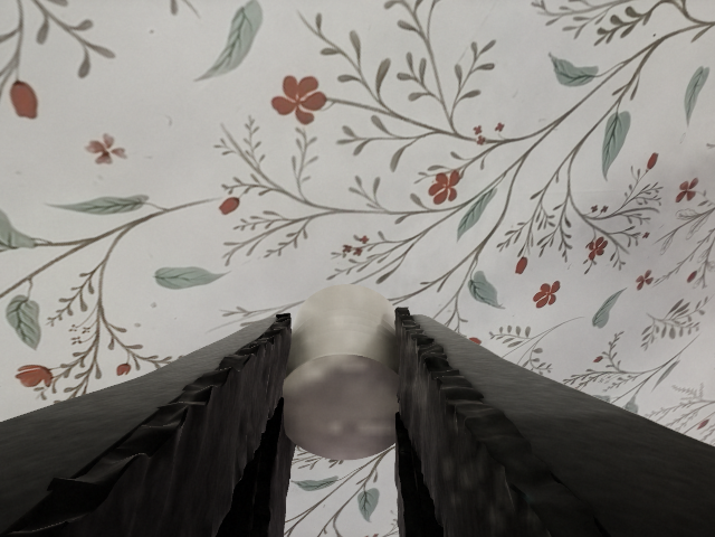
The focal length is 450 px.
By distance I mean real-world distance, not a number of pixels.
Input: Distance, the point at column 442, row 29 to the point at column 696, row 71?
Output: 13.4 cm.
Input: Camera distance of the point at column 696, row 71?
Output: 21.2 cm.
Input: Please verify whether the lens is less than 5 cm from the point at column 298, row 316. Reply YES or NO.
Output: NO.
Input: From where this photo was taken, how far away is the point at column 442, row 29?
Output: 17.0 cm.
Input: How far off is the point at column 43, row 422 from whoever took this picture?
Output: 2.8 cm.
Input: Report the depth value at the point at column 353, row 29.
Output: 16.1 cm.
